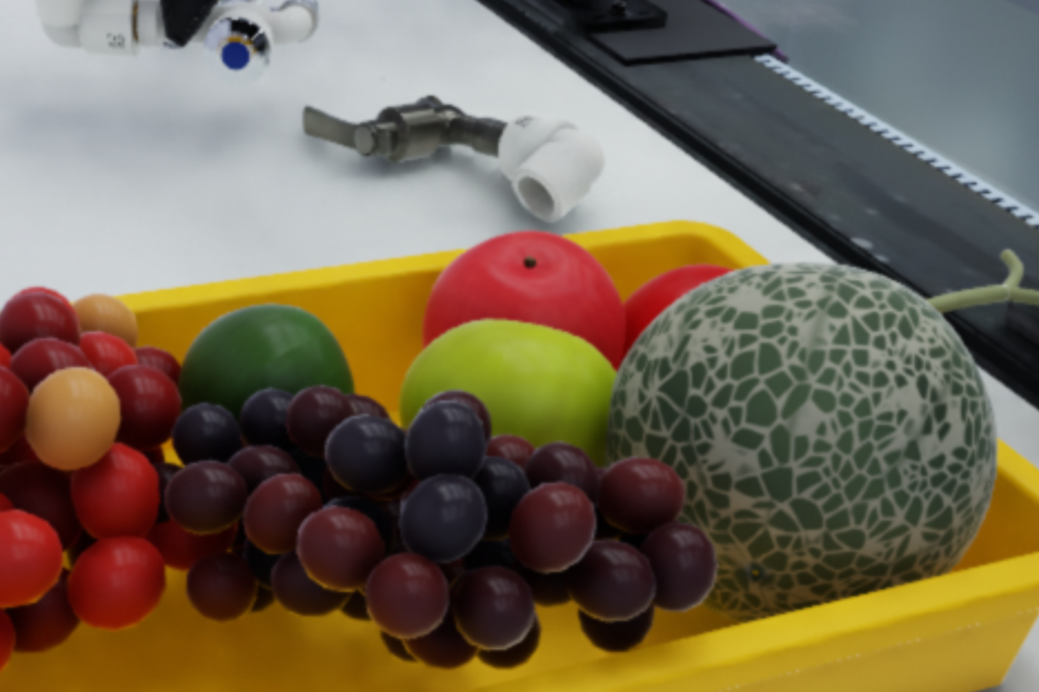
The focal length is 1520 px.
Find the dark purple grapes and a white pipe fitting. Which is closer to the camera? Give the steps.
Dark purple grapes: at (328, 530), depth ≈ 38.7 cm
White pipe fitting: at (92, 18), depth ≈ 82.4 cm
Comparison: 38.7 < 82.4
Closer to the camera: dark purple grapes
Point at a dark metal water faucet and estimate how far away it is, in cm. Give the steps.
Position in the image: (397, 125)
Edges: (403, 105), (406, 160)
Size in pixels = √((406 − 403)² + (160 − 105)²) = 55 px
Physical size ≈ 2.9 cm
Depth = focal length × physical size / size in pixels = 1520 × 2.9 / 55 = 80.1 cm
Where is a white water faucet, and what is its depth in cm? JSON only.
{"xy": [230, 41], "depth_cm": 78.6}
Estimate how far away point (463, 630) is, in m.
0.391
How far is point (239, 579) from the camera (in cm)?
45.3
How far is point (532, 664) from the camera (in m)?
0.499
